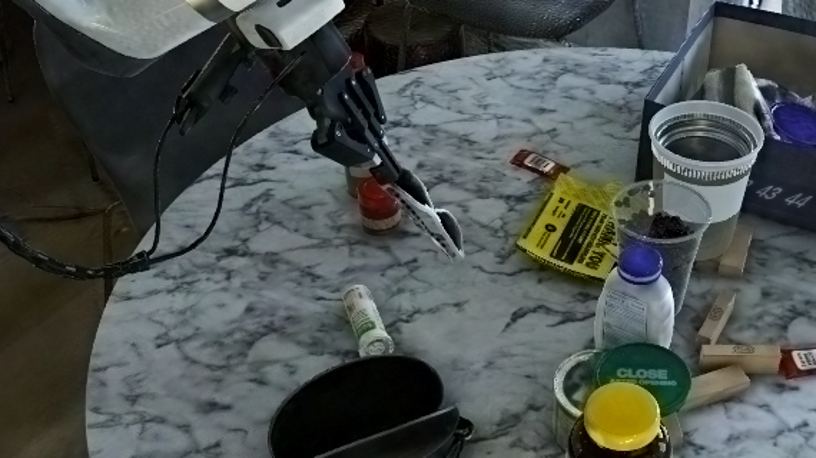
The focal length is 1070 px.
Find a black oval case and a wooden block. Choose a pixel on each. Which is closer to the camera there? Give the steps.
Black oval case: at (390, 434), depth ≈ 88.7 cm
Wooden block: at (755, 357), depth ≈ 102.0 cm
Depths: 88.7 < 102.0
Answer: black oval case
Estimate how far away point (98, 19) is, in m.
0.795
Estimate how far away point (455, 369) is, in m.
1.032
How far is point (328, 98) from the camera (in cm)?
96.8
